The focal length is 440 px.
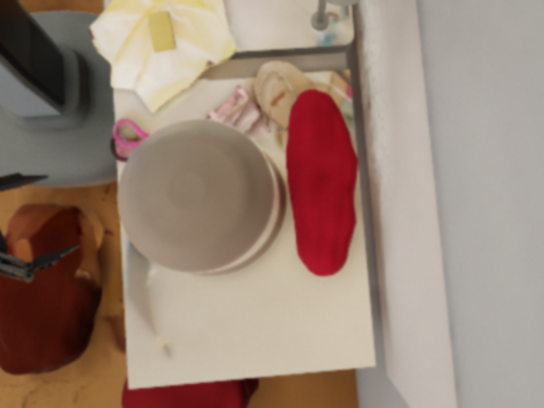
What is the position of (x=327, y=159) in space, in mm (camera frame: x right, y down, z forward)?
(109, -86, 848)

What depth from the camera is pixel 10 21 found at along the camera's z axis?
3.305 feet

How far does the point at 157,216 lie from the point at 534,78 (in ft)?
1.741

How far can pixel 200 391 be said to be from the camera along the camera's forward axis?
4.540 ft

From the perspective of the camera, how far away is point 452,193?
1.736 feet

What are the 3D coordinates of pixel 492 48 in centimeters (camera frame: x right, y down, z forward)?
(20.9, -14.7, 40.4)

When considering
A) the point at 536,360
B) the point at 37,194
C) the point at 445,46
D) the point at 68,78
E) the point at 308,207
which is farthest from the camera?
the point at 37,194

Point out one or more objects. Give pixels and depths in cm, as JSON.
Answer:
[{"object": "large rounded dome", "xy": [166, 189], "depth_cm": 68.4}, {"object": "pink handled scissors", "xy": [131, 143], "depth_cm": 94.8}]

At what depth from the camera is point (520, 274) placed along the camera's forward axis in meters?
0.382

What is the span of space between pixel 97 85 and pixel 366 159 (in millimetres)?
886

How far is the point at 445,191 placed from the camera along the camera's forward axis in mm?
553

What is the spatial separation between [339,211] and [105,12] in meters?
0.662

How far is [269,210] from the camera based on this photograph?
73.7 centimetres

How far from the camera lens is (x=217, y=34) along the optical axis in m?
0.958

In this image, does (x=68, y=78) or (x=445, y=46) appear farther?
(x=68, y=78)

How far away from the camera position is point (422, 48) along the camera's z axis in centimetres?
59.8

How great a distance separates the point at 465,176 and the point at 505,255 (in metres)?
0.113

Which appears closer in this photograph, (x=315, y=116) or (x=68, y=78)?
(x=315, y=116)
